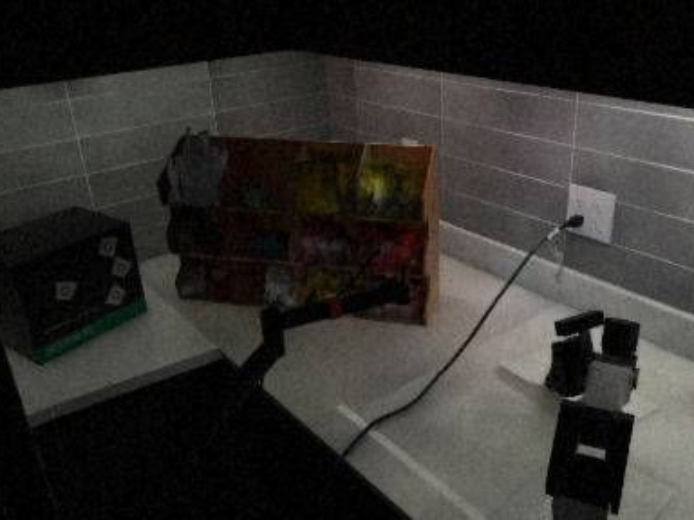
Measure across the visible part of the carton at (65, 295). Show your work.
Real span ≈ 33.8 cm
Edge pixels: (38, 218), (82, 344)
Apparent span = √((82 - 38)² + (344 - 218)²) = 133 px
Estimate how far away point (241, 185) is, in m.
1.698
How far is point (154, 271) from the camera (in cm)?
193.9
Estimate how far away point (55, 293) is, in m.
1.494
